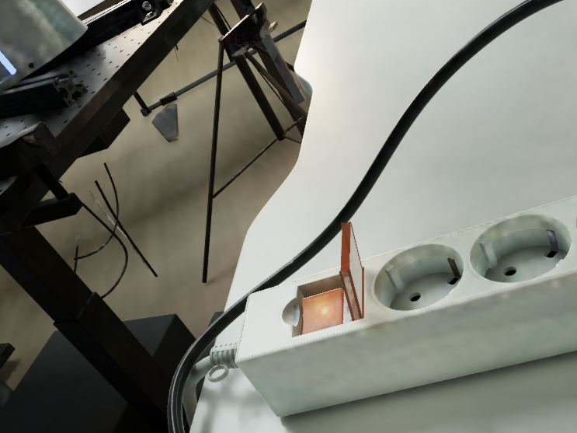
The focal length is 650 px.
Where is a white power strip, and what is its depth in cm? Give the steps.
Location: (432, 302)
Edge pixels: (437, 237), (468, 374)
Size in the image = √((468 - 437)² + (374 - 237)²) = 140 px
Actual size ≈ 6.0 cm
Distance = focal length · actual size / size in the image = 650 · 6.0 / 140 = 27.9 cm
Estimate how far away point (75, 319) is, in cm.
117.7
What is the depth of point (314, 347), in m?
0.275
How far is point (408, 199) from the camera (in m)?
0.394
